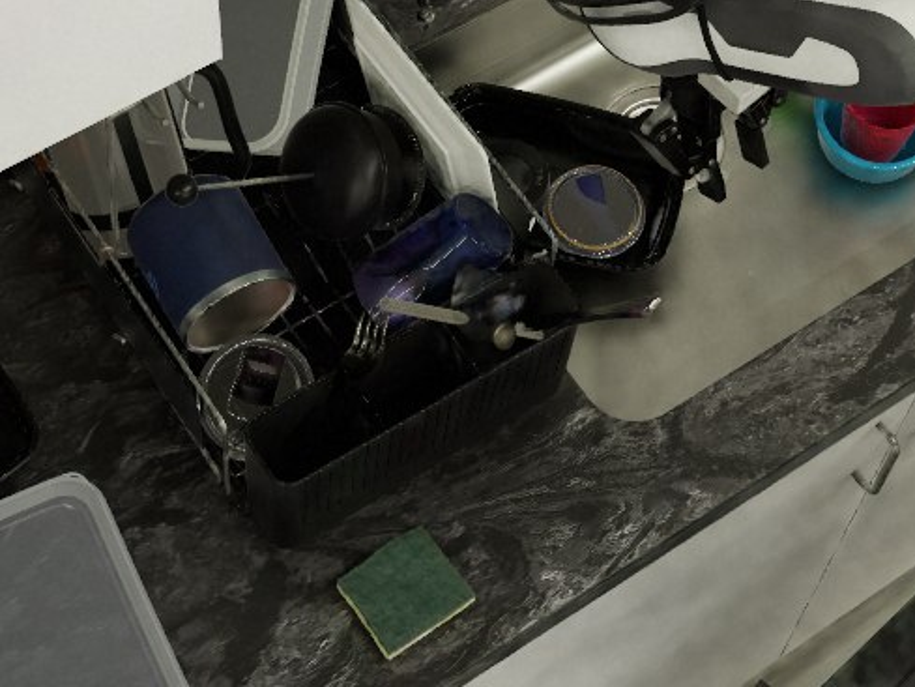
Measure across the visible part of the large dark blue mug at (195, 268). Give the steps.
Real span ≈ 8.9 cm
Edge pixels: (153, 293), (263, 230)
Span in the image = sqrt((263 - 153)^2 + (293 - 230)^2) = 127 px
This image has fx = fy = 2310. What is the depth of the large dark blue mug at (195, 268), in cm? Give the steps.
Depth = focal length * real span / span in the image = 2310 * 8.9 / 127 = 161.9 cm
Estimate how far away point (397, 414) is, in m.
1.731
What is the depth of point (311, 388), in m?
1.626
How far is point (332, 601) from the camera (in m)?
1.717
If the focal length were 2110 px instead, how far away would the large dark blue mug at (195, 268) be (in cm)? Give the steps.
Depth = focal length * real span / span in the image = 2110 * 8.9 / 127 = 147.9 cm
